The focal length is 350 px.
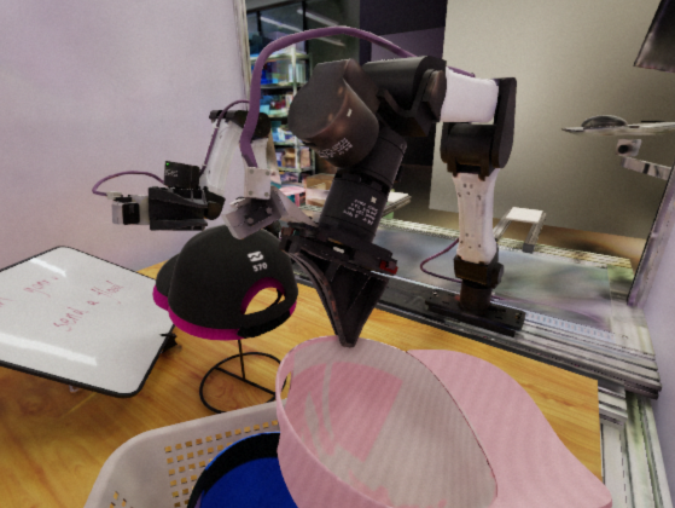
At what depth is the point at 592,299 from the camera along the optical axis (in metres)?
0.82

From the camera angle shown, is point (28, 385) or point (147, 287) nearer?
point (28, 385)

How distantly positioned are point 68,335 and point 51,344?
0.106 ft

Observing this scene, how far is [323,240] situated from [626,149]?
0.98 metres

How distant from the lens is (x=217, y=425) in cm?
39.2

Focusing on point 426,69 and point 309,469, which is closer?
point 309,469

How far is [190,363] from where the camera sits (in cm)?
64.0

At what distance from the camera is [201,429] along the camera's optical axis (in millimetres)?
387

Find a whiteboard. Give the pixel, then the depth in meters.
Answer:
[47,296], 0.596 meters

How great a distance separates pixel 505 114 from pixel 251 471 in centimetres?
53.6

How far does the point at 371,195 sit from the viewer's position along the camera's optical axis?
1.024 ft

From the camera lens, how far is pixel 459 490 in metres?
0.28

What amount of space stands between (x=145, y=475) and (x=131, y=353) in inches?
9.68

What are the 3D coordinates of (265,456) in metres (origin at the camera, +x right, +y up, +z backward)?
(-0.075, -0.207, -0.359)

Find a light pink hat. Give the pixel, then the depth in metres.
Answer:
(434, 429), 0.331 metres

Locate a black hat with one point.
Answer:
[190,283]

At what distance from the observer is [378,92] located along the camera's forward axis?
291 mm

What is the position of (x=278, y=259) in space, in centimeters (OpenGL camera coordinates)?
(-8.0, -0.6, -46.7)

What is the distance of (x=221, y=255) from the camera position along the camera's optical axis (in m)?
0.43

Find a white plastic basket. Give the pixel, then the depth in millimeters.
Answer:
(139, 474), 369 millimeters

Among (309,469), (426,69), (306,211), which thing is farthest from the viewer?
(306,211)
